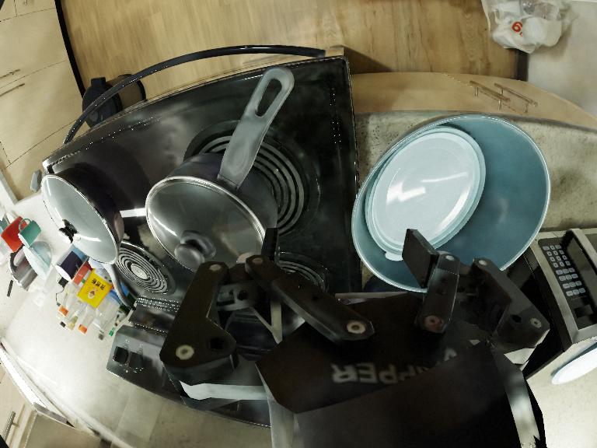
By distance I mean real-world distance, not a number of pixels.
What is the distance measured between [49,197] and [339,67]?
0.62 metres

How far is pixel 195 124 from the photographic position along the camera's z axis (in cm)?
34.8

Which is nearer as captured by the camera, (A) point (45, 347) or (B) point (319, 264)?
(B) point (319, 264)

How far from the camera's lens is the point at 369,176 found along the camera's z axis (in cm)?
27.7

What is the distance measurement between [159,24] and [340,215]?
1380 millimetres

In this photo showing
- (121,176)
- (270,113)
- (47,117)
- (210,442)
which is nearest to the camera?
(270,113)

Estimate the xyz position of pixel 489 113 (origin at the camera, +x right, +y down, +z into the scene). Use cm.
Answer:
(30.9, -17.9, 31.6)

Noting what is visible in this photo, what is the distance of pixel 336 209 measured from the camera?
0.41m

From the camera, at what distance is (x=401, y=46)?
895 millimetres

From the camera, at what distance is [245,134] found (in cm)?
23.8

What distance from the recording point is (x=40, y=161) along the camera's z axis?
35.31 inches

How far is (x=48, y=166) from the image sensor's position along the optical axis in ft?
1.44

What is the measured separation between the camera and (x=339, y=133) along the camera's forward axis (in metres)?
0.32

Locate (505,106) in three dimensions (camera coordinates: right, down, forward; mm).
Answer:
(493, -278, 438)

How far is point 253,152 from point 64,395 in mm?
1220

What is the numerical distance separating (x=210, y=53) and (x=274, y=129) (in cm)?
17.6

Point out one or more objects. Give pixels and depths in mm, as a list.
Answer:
- saucepan (232,163): 277 mm
- door (43,89): 819 mm
- glass lid (72,229): 418 mm

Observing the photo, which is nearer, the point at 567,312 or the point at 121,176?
the point at 567,312
